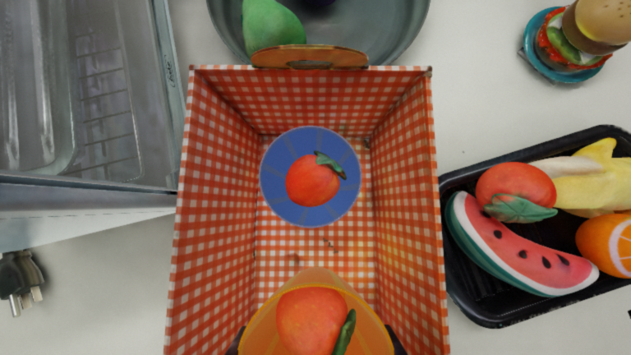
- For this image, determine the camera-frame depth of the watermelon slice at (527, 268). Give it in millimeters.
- Somewhere near 187 millimeters.
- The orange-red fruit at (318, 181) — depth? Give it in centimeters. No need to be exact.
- Its depth is about 18 centimeters.
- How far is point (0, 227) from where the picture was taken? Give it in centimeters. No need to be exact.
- About 10 centimeters.
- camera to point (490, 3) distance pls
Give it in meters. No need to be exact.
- The camera is 0.27 meters from point (490, 3).
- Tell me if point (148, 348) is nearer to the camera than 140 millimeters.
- nope
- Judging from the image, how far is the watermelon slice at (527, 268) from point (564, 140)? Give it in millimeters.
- Around 143 millimeters, point to point.
